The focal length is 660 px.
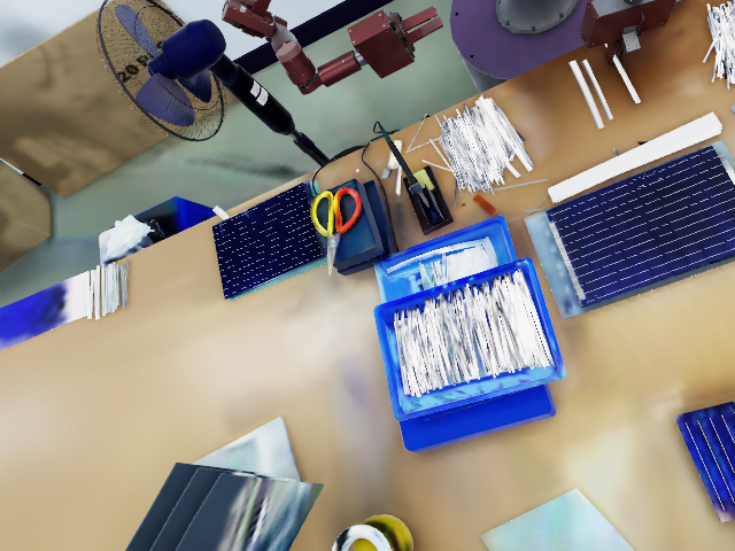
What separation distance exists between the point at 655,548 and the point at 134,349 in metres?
1.272

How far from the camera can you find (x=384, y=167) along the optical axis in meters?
1.554

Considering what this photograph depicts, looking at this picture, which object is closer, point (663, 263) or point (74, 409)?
point (663, 263)

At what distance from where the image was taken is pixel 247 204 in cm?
169.0

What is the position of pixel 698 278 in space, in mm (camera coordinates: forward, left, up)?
(1207, -609, -5)

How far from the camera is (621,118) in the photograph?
135.1 cm

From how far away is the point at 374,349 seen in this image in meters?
1.431

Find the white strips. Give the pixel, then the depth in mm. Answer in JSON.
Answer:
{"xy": [686, 132], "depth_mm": 1279}

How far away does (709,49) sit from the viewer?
130.7 centimetres

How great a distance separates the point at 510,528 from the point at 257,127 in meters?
2.012

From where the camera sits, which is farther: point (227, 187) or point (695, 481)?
point (227, 187)

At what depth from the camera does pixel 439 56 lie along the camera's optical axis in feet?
8.123

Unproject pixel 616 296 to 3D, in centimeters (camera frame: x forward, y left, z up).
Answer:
(125.3, -47.5, -4.1)

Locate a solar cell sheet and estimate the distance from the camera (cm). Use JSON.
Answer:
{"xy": [610, 254], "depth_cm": 125.5}

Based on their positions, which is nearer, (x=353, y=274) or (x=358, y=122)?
(x=353, y=274)

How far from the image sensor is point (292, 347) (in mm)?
1517

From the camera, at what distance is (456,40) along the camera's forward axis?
6.902 feet

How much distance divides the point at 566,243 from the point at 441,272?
26.8cm

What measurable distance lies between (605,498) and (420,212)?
2.262ft

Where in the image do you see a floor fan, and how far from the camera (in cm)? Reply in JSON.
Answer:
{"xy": [193, 54], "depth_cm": 159.2}

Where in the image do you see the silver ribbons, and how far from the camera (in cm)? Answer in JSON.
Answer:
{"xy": [510, 344], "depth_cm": 121.9}
